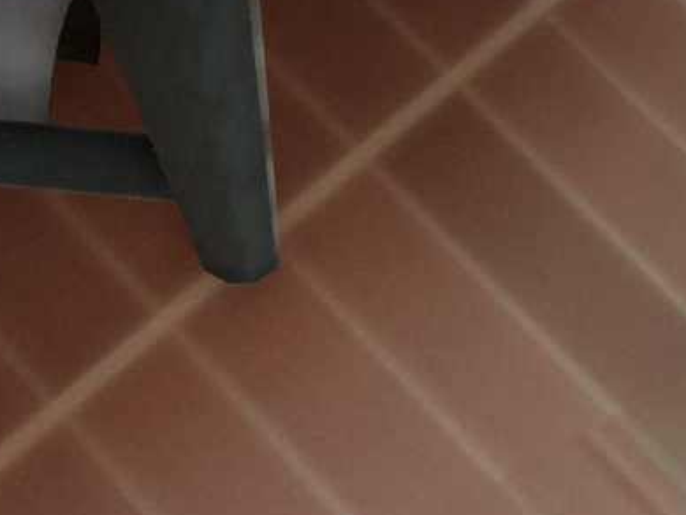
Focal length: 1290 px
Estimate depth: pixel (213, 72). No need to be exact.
approximately 11 in
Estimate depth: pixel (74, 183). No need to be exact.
approximately 13 in
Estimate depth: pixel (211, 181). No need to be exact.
approximately 13 in
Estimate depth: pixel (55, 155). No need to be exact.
approximately 13 in
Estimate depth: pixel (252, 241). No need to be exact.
approximately 14 in
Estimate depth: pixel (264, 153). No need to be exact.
approximately 13 in
